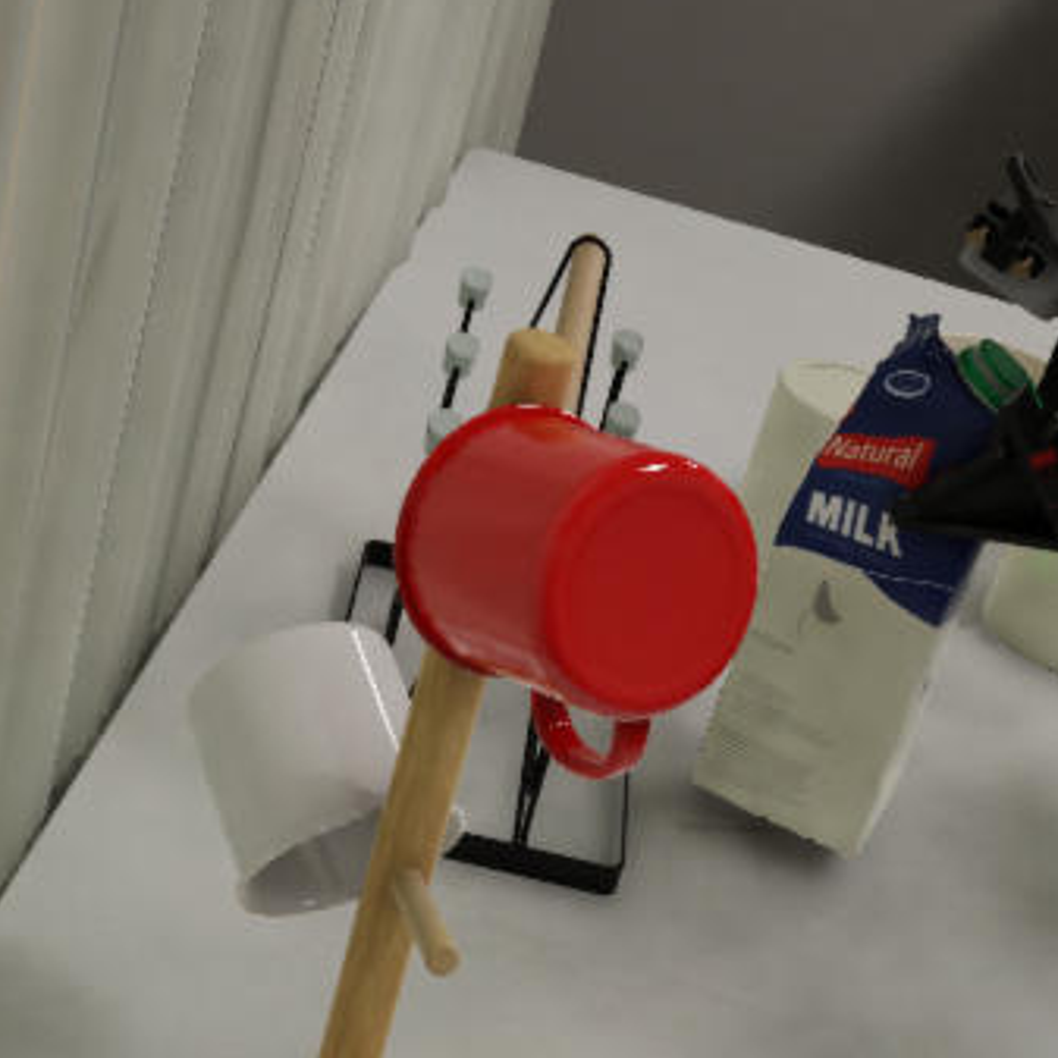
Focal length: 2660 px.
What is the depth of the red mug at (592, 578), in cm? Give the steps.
True size ≈ 9.5 cm
Endpoints: (441, 442), (710, 684)
Apparent size = √((710 - 441)² + (684 - 442)²) = 362 px
Depth = focal length · true size / apparent size = 2660 · 9.5 / 362 = 69.8 cm
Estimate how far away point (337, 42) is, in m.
1.151
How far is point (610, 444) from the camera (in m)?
0.652
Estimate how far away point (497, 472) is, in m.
0.660
